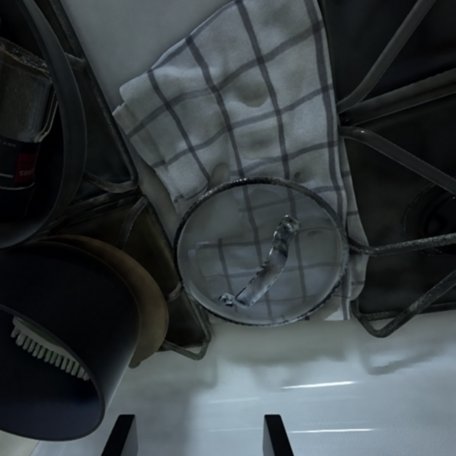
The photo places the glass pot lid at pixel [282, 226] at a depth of 19 cm.
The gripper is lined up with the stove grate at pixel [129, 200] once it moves 8 cm to the left and 10 cm up.
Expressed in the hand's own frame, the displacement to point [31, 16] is 8 cm to the left, 20 cm up and 4 cm forward.
